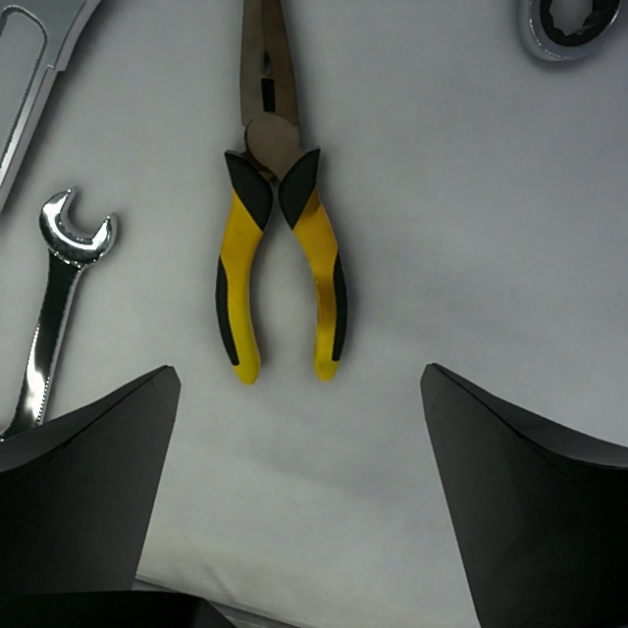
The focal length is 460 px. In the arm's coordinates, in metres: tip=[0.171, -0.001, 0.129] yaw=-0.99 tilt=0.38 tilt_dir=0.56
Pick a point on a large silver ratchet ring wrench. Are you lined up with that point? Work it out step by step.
Large silver ratchet ring wrench: at (546, 34)
Going straight down, the gripper lands at: (296, 280)
Gap right in the picture ≈ 0.086 m
Gap up in the picture ≈ 0.095 m
Picture right, in the arm's axes = (cos(yaw), sin(yaw)) = (cos(-0.99), sin(-0.99)) = (0.549, -0.836)
Picture up, in the arm's axes = (-sin(yaw), cos(yaw)) = (0.836, 0.549)
Move = gap right * picture right + gap up * picture up = 0.086 * (0.549, -0.836) + 0.095 * (0.836, 0.549) = (0.127, -0.020) m
Target = tip + move = (0.171, -0.001) + (0.127, -0.020) = (0.298, -0.021) m
Distance to move = sqrt(0.127^2 + (-0.020)^2) = 0.129 m
Lined up (within 0.02 m)? 0.129 >= 0.02, so no
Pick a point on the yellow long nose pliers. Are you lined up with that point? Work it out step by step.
Yellow long nose pliers: at (270, 96)
Going straight down, the gripper lands at: (296, 280)
Gap right in the picture ≈ -0.009 m
Gap up in the picture ≈ 0.075 m
Picture right, in the arm's axes = (cos(yaw), sin(yaw)) = (cos(-0.99), sin(-0.99)) = (0.549, -0.836)
Picture up, in the arm's axes = (-sin(yaw), cos(yaw)) = (0.836, 0.549)
Move = gap right * picture right + gap up * picture up = -0.009 * (0.549, -0.836) + 0.075 * (0.836, 0.549) = (0.058, 0.049) m
Target = tip + move = (0.171, -0.001) + (0.058, 0.049) = (0.229, 0.048) m
Distance to move = sqrt(0.058^2 + 0.049^2) = 0.076 m
Lined up (within 0.02 m)? 0.076 >= 0.02, so no
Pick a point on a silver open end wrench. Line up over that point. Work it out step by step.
Silver open end wrench: at (50, 330)
Going straight down, the gripper lands at: (296, 280)
Gap right in the picture ≈ -0.111 m
Gap up in the picture ≈ -0.020 m
Picture right, in the arm's axes = (cos(yaw), sin(yaw)) = (cos(-0.99), sin(-0.99)) = (0.549, -0.836)
Picture up, in the arm's axes = (-sin(yaw), cos(yaw)) = (0.836, 0.549)
Move = gap right * picture right + gap up * picture up = -0.111 * (0.549, -0.836) + (-0.020) * (0.836, 0.549) = (-0.078, 0.082) m
Target = tip + move = (0.171, -0.001) + (-0.078, 0.082) = (0.093, 0.081) m
Distance to move = sqrt((-0.078)^2 + 0.082^2) = 0.113 m
Lined up before moving (within 0.02 m)? 0.113 >= 0.02, so no
